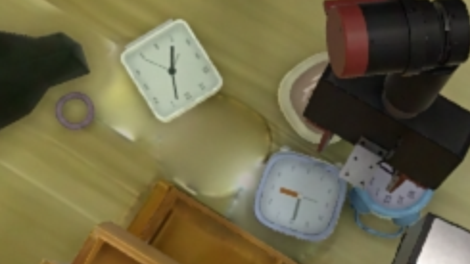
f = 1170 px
Q: Looking at the picture, what's the actual width of the white square alarm clock @ (179, 87)?
A: 0.3 ft
Q: Can you estimate how wide the light blue square alarm clock @ (302, 182) actually is?
A: 0.3 ft
